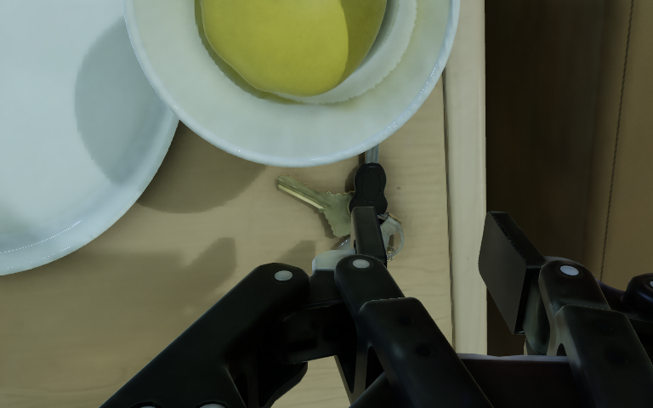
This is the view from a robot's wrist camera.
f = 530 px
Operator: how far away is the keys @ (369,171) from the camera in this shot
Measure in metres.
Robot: Estimated at 0.259 metres.
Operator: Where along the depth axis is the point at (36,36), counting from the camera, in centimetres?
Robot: 23.7 centimetres from the camera.
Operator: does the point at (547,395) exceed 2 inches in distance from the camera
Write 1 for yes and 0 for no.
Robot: 1
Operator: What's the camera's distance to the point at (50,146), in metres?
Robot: Roughly 0.257 metres from the viewpoint.
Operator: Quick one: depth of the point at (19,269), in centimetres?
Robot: Close to 26.8 centimetres.
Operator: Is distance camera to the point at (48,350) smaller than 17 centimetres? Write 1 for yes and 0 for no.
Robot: 0
